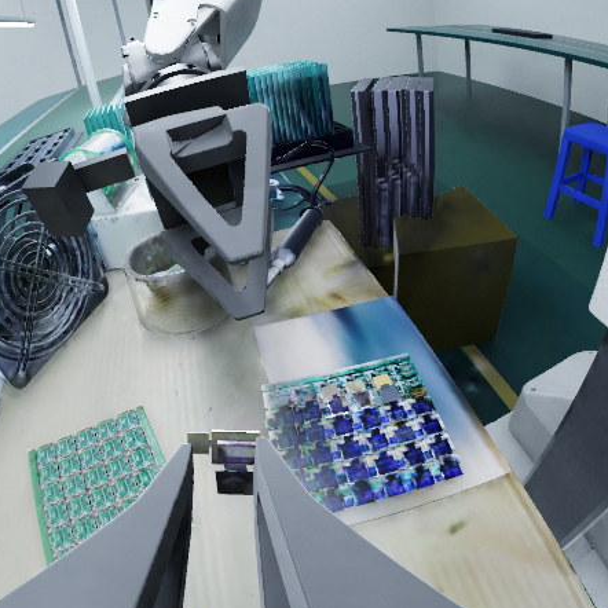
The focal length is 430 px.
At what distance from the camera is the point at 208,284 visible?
210mm

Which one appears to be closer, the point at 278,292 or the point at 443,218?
the point at 278,292

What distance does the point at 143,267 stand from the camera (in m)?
0.39

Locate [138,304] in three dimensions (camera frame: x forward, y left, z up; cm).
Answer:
(35.8, 14.6, -0.2)

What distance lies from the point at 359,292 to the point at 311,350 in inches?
3.38

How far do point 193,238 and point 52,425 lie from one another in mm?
203

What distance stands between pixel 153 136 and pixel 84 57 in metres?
1.27

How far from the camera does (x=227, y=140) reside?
185 millimetres

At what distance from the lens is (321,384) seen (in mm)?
310

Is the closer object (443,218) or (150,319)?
(150,319)

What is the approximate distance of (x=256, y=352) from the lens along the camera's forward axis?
346 millimetres

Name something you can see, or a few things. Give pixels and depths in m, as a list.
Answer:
- component (234, 472): 0.112 m
- circuit board panel (278, 400): 0.299 m
- flat rectangular sheet (356, 329): 0.354 m
- black fume fan (66, 284): 0.355 m

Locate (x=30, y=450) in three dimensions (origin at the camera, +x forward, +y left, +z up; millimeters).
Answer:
(268, 203, -120)

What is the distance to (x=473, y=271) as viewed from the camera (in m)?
1.13

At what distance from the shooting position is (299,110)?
2.040ft

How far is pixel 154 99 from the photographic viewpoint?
0.19 meters

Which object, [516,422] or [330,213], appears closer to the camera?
[516,422]

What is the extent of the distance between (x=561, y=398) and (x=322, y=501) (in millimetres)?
605
